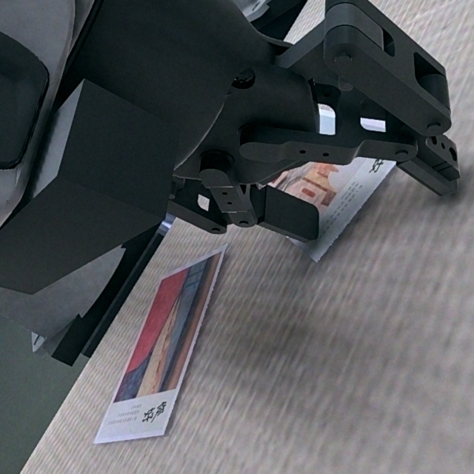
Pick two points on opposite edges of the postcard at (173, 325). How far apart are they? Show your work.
True size ≈ 13.8 cm
Endpoints: (128, 439), (202, 256)
Size in the image = √((202 − 128)² + (439 − 256)²) = 197 px
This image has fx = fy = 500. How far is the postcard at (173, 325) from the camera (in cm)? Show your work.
Distance from the camera = focal length × true size ÷ size in the image = 500 × 13.8 ÷ 197 = 35.0 cm
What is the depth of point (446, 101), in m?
0.177
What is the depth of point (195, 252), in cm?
41.2
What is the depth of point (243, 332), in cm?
29.0
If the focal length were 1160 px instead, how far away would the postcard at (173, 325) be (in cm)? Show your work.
Distance from the camera = focal length × true size ÷ size in the image = 1160 × 13.8 ÷ 197 = 81.3 cm
